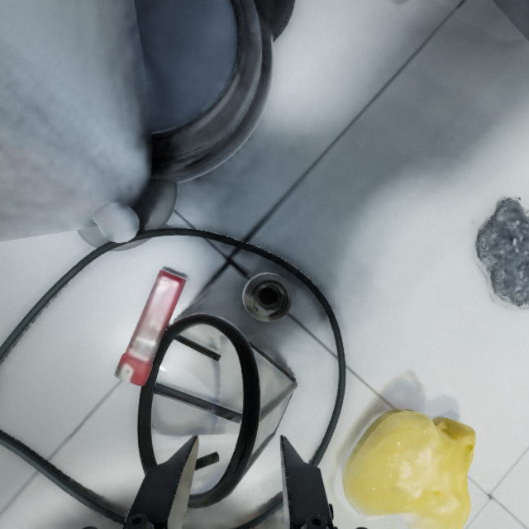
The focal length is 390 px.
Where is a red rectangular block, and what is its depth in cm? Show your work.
Location: (158, 299)
Edges: (128, 381), (172, 272)
Size in pixels = √((172 − 128)² + (381 − 272)²) = 118 px
Physical size ≈ 8.5 cm
Depth = focal length × physical size / size in pixels = 390 × 8.5 / 118 = 28.1 cm
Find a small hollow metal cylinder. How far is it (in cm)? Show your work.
Location: (275, 296)
Edges: (250, 279), (285, 314)
Size in pixels = √((285 − 250)² + (314 − 279)²) = 49 px
Physical size ≈ 3.7 cm
Depth = focal length × physical size / size in pixels = 390 × 3.7 / 49 = 29.4 cm
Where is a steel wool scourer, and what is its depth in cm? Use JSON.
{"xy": [516, 240], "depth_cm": 30.9}
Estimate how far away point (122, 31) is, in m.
0.089
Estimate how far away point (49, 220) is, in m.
0.121
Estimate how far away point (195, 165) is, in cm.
28.0
